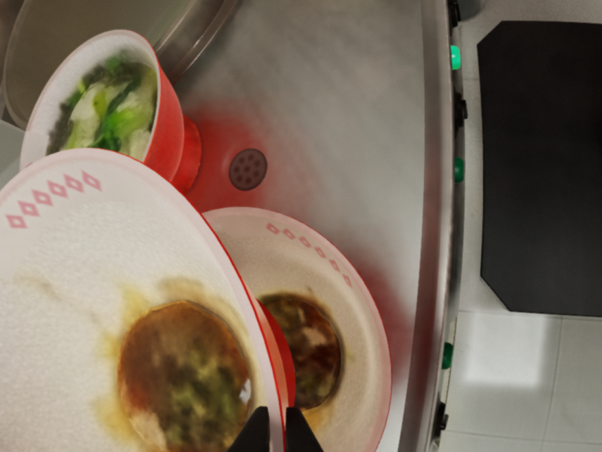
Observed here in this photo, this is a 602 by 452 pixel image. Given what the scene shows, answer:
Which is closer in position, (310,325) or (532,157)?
(310,325)

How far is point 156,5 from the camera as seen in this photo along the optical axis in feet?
2.391

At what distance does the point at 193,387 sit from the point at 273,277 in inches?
4.64

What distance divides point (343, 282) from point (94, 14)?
701 millimetres

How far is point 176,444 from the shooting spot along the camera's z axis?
18.3 centimetres

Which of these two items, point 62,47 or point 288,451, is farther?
point 62,47

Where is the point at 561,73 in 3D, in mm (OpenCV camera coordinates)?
(530, -314, 739)

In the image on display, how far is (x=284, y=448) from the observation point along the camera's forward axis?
88mm

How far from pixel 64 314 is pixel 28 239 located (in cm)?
4.9

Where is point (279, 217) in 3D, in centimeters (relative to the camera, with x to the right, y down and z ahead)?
(-1.1, -0.4, 22.1)

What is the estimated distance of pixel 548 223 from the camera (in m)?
0.718

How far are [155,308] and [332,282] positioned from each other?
0.347 ft

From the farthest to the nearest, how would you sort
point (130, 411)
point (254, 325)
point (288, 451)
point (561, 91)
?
point (561, 91) → point (130, 411) → point (254, 325) → point (288, 451)

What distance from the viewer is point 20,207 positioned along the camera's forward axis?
0.151m

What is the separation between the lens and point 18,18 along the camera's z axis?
1.723 ft

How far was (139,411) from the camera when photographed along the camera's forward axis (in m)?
0.194

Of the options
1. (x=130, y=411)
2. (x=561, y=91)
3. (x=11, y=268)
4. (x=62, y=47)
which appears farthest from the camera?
(x=561, y=91)

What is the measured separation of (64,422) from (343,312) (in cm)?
17.6

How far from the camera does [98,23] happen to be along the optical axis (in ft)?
2.173

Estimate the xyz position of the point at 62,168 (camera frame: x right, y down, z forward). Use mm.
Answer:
(-84, -21, 137)

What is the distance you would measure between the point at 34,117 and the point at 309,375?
330 millimetres

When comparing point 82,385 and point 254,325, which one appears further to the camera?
point 82,385

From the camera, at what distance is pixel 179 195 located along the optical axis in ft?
0.358
